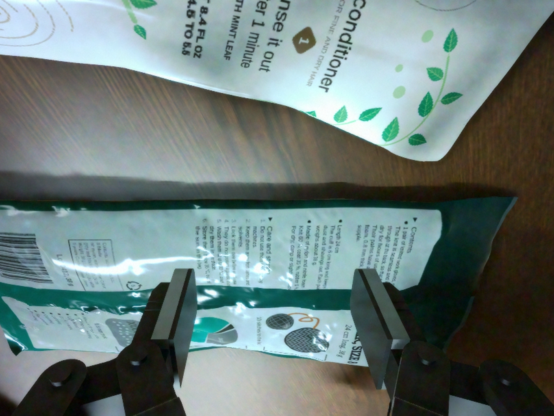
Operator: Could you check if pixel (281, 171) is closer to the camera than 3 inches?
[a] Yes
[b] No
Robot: b
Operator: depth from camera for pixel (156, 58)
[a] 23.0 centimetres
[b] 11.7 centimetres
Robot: b
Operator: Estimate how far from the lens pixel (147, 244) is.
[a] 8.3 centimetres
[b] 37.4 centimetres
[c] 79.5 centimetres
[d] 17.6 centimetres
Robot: d
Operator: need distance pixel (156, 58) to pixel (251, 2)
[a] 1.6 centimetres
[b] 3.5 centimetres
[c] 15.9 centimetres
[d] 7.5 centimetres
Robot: b
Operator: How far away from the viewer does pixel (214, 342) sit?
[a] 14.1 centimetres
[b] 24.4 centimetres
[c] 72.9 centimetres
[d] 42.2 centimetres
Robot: b
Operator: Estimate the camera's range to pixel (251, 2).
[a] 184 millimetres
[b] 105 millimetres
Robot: b
